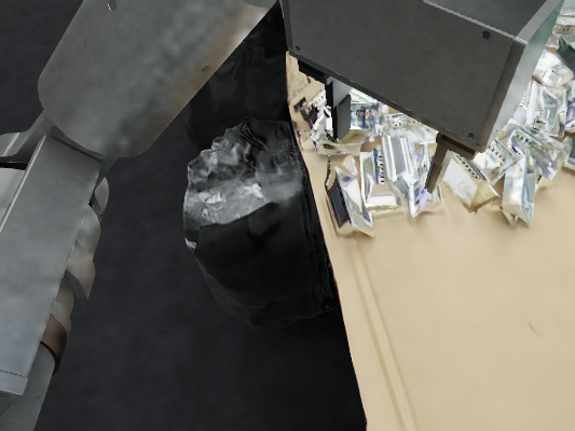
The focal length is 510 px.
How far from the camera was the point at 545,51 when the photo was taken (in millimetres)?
516

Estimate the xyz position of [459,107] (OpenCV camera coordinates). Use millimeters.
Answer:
(97, -61, 283)

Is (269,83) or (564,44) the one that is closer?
(564,44)

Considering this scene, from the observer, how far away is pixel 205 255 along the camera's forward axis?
85.3 cm

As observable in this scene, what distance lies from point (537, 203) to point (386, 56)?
0.807 ft

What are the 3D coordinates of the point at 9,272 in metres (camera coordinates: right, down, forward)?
(-0.113, 0.023, 0.208)

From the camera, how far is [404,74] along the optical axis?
0.294 m

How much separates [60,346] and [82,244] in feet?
0.175

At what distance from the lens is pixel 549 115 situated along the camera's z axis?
49.7 cm

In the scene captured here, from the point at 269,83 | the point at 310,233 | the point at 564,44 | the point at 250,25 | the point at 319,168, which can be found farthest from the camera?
the point at 269,83

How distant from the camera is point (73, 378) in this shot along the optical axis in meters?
1.181

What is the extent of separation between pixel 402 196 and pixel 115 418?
0.952m

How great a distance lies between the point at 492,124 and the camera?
0.276 m

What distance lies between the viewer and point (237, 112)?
1.076m

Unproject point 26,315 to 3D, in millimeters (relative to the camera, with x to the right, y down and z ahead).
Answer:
(-104, 40, 204)

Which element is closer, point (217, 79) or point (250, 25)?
point (250, 25)

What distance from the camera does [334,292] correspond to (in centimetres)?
94.5

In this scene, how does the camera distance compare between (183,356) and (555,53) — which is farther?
(183,356)

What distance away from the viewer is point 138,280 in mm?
1304

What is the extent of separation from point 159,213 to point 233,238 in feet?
2.174

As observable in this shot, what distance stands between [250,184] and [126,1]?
590mm

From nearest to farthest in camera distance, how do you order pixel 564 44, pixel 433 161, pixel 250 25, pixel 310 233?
pixel 250 25 → pixel 433 161 → pixel 564 44 → pixel 310 233
